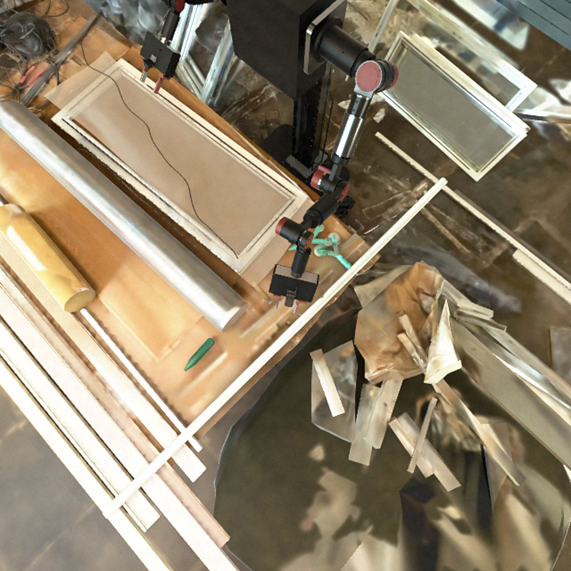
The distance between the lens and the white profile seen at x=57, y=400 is 1154mm.
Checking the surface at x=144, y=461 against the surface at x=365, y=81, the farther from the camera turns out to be the surface at x=144, y=461.
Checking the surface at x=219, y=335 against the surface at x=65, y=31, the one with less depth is the surface at x=219, y=335.
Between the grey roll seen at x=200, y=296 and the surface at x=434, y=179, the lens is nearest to the grey roll seen at x=200, y=296.
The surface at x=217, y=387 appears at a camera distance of 1177mm.
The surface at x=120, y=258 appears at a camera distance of 1280mm.
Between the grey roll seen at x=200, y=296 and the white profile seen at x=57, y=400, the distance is 586mm.
